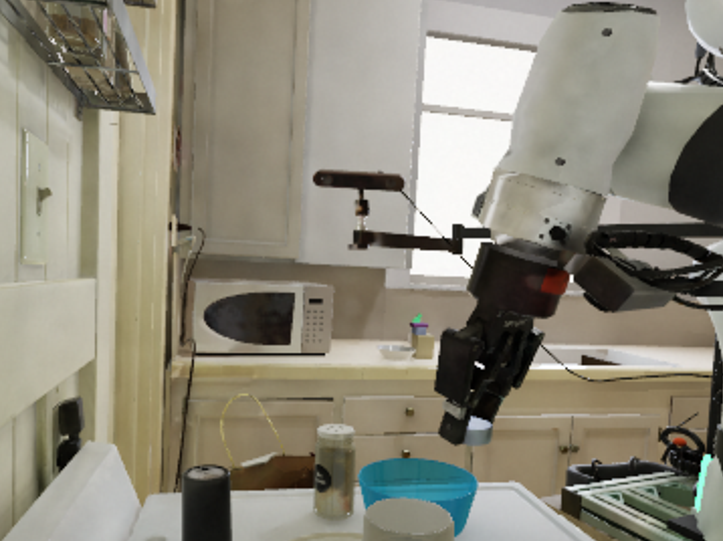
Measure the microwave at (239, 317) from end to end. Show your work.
Physical size ≈ 49.8 cm
Opposite edges: (185, 317), (330, 317)
Size in pixels = 330 - 185 = 145 px
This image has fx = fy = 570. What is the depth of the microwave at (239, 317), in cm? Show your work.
Distance from the camera = focal length · physical size / size in pixels = 570 · 49.8 / 145 = 195.8 cm
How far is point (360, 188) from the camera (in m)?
1.096
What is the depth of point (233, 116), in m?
2.005
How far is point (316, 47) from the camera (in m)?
2.041
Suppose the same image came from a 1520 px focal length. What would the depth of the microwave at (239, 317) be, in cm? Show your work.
Distance from the camera = focal length · physical size / size in pixels = 1520 · 49.8 / 145 = 522.0 cm
